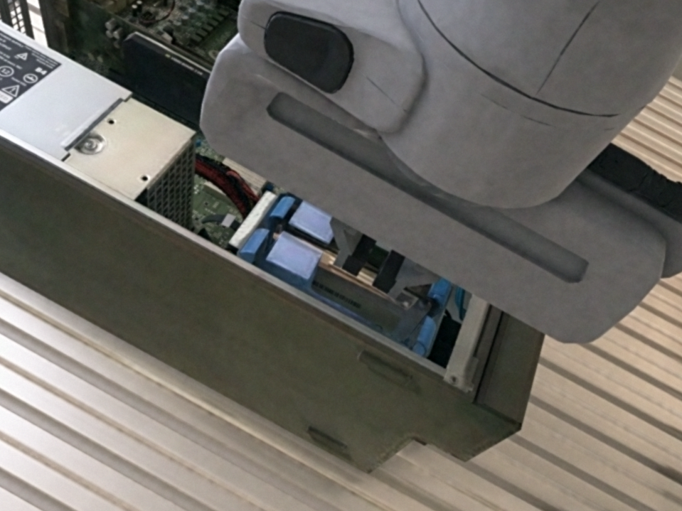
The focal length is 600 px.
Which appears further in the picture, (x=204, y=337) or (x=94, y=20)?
(x=94, y=20)

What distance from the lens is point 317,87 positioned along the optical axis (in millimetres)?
200

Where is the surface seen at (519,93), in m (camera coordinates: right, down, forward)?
(0.048, -0.044, 0.161)

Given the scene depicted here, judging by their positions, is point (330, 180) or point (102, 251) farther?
point (102, 251)

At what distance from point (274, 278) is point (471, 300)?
10.8 cm

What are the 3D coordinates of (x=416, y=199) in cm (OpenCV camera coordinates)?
(3.1, -2.3, 24.3)

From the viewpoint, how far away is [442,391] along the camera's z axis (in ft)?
0.987

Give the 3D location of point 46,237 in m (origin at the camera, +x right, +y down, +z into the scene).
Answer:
(-0.178, -0.011, 0.363)

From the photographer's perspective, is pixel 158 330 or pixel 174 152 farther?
pixel 158 330

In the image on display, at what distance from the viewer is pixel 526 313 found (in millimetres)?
266

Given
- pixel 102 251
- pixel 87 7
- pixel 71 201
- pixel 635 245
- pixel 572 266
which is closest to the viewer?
pixel 635 245

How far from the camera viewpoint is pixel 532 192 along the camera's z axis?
19.5cm

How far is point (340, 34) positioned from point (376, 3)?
0.050 feet

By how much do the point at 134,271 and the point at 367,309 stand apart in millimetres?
139

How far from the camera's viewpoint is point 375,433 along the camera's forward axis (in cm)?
37.4

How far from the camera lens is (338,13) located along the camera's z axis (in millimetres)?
181

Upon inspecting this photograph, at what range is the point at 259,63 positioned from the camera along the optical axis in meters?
0.214

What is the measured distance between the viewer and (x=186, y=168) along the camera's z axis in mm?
356

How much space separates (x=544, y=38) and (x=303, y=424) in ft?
1.059

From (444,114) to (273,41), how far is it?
0.062 meters

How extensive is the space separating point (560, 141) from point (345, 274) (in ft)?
0.592

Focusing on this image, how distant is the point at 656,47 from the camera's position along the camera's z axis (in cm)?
15.3

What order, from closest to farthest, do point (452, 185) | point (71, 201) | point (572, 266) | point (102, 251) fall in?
point (452, 185) → point (572, 266) → point (71, 201) → point (102, 251)
